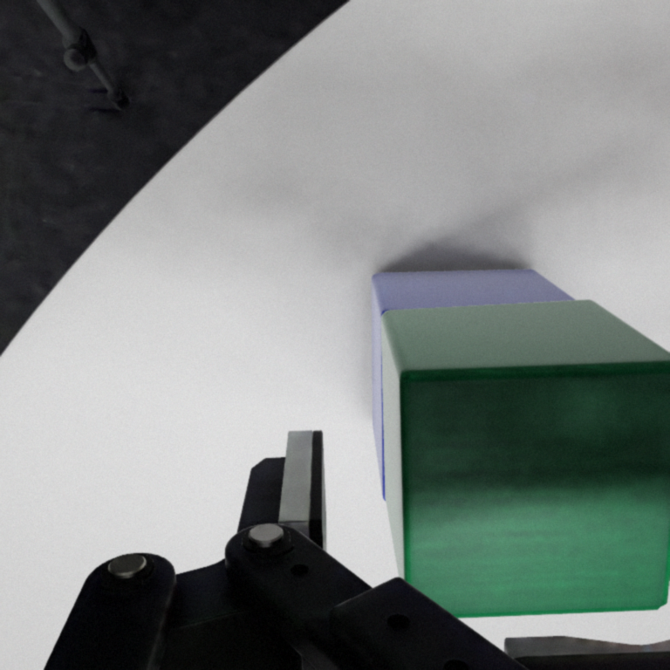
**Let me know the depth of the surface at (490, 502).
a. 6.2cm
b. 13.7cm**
b.

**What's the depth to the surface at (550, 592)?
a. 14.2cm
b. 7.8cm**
a.

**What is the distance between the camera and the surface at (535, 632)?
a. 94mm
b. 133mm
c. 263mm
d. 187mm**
c.

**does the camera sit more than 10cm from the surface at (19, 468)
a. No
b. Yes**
b.

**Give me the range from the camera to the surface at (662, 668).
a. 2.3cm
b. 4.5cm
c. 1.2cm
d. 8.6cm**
d.

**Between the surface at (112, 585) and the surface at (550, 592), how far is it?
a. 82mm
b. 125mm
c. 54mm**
a.

